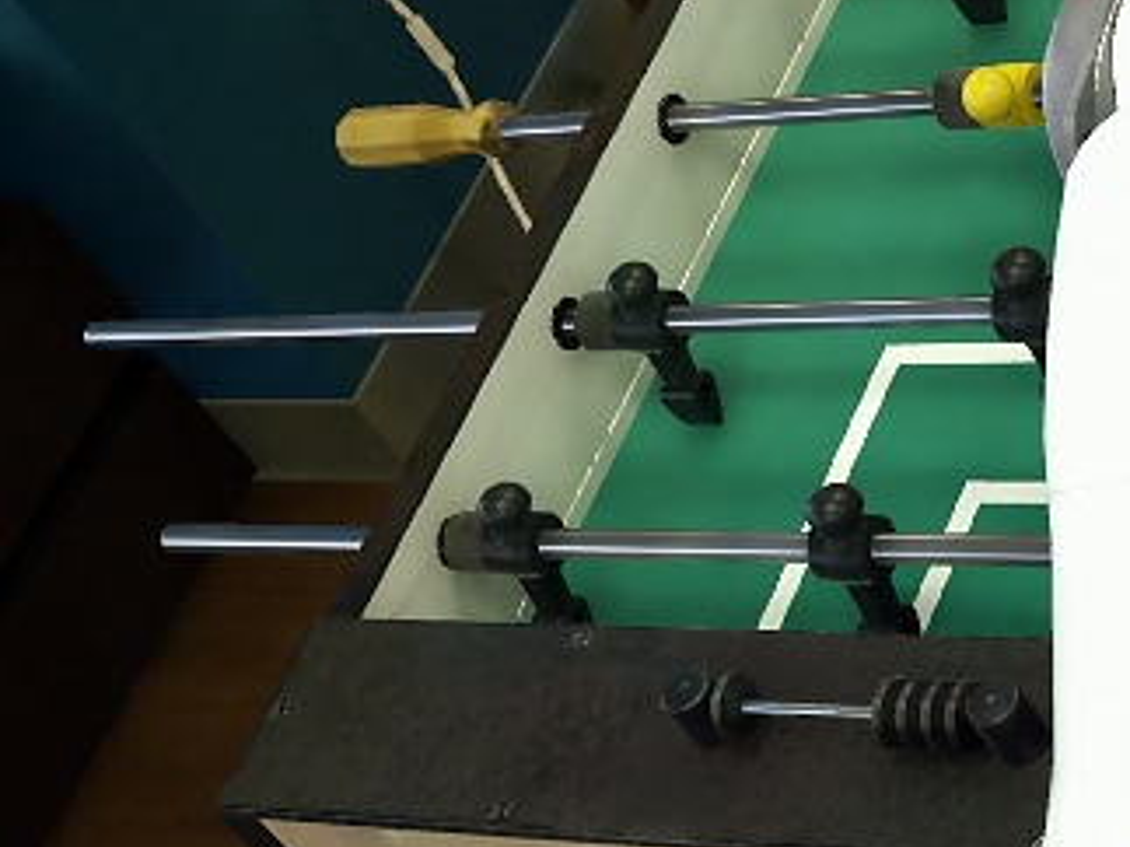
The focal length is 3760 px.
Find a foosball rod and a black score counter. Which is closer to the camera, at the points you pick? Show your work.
Foosball rod: pixel (848, 530), depth ≈ 179.6 cm
Black score counter: pixel (1016, 726), depth ≈ 159.8 cm
Comparison: 159.8 < 179.6
Closer to the camera: black score counter
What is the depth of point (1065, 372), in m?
0.970
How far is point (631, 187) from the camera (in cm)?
207.9
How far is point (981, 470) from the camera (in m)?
1.922
